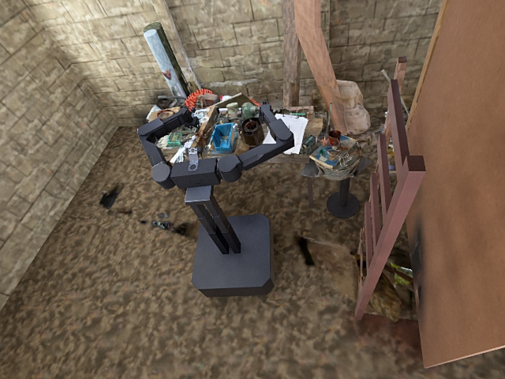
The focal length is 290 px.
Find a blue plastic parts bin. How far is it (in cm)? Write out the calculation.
Location: (218, 131)
Edge pixels: (211, 136), (234, 136)
Span in pixels = 234 - 211 = 23 px
True span ≈ 17.6 cm
Distance from the camera = focal length · true span / span in pixels = 290 · 17.6 / 23 = 221.9 cm
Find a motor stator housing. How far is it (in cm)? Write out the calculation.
Location: (253, 132)
Edge pixels: (248, 118), (256, 145)
Span in pixels = √((256 - 248)² + (145 - 118)²) = 28 px
True span ≈ 21.3 cm
Distance from the camera = focal length · true span / span in pixels = 290 · 21.3 / 28 = 220.6 cm
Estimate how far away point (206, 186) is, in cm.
166.7
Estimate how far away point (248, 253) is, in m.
2.194
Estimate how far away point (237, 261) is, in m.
2.173
